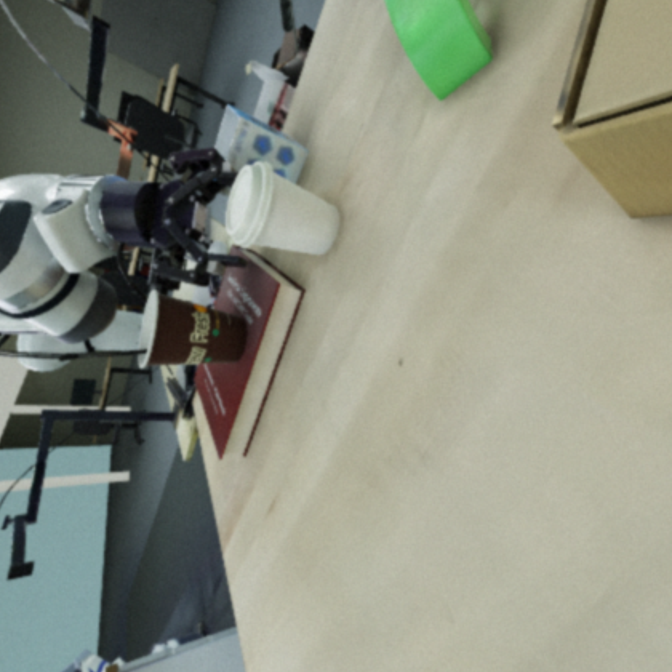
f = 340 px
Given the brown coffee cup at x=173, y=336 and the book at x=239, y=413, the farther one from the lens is the book.
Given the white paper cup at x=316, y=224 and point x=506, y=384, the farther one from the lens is the white paper cup at x=316, y=224.
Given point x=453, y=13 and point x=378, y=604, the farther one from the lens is point x=378, y=604.
